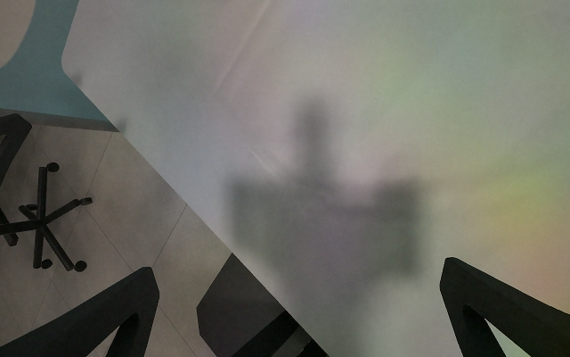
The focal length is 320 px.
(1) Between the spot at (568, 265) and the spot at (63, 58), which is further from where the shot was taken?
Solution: Comparing the spot at (63, 58) with the spot at (568, 265), the object at greater depth is the spot at (63, 58).
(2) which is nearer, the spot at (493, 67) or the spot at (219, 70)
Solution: Comparing the spot at (493, 67) and the spot at (219, 70), the smaller distance from the camera belongs to the spot at (493, 67).
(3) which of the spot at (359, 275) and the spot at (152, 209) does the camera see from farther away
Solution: Given the spot at (359, 275) and the spot at (152, 209), the farther one from the lens is the spot at (152, 209).
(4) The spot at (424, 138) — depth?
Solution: The estimated depth of the spot at (424, 138) from the camera is 22.2 cm.
